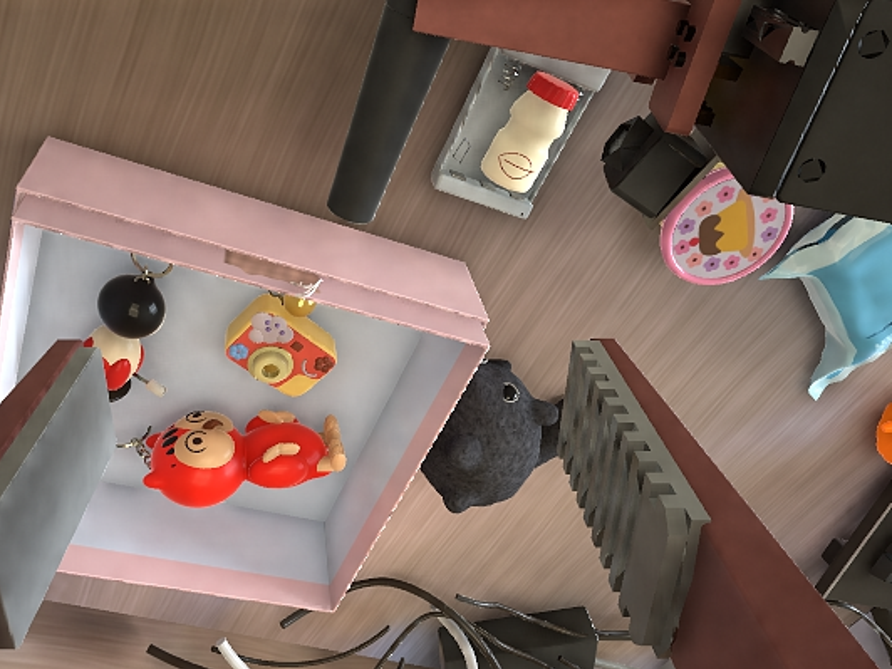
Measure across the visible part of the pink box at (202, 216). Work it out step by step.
Real size: about 19.6 cm
Edge pixels: (25, 173), (474, 284)
Size in pixels = sqrt((474 - 25)^2 + (284 - 173)^2) = 463 px
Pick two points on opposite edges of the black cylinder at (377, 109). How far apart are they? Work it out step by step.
Real size: about 1.9 cm
Edge pixels: (355, 103), (415, 121)
Size in pixels = sqrt((415 - 355)^2 + (121 - 103)^2) = 63 px
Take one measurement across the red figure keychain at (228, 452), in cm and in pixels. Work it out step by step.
Real size: about 9.8 cm
Edge pixels: (151, 471), (338, 426)
Size in pixels = sqrt((338 - 151)^2 + (471 - 426)^2) = 192 px
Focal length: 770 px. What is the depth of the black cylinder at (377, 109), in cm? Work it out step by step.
Distance = focal length * real size / size in pixels = 770 * 1.9 / 63 = 23.2 cm
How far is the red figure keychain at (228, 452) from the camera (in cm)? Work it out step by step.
Distance = focal length * real size / size in pixels = 770 * 9.8 / 192 = 39.3 cm
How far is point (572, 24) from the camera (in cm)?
20.5
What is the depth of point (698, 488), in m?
0.083
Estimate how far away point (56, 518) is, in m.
0.097
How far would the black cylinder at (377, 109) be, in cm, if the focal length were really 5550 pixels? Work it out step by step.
Distance = focal length * real size / size in pixels = 5550 * 1.9 / 63 = 167.4 cm
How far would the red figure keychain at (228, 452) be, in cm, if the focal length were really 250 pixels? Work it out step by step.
Distance = focal length * real size / size in pixels = 250 * 9.8 / 192 = 12.8 cm
